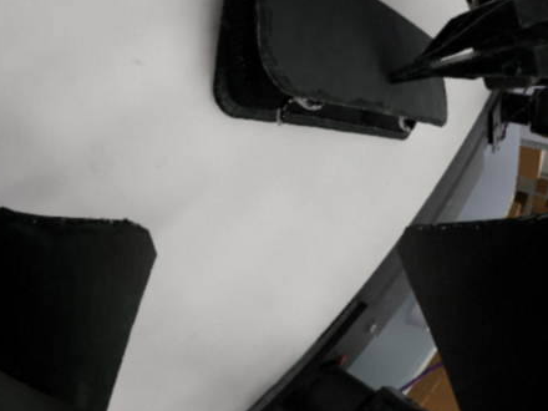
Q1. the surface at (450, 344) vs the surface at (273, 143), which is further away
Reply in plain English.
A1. That would be the surface at (273, 143).

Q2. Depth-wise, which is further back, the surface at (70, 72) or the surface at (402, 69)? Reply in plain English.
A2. The surface at (402, 69) is more distant.

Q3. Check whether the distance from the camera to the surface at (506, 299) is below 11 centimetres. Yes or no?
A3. yes

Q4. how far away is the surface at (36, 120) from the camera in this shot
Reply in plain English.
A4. About 11.8 centimetres.

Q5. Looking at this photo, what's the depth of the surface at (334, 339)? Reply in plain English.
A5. It's about 31.7 centimetres away.

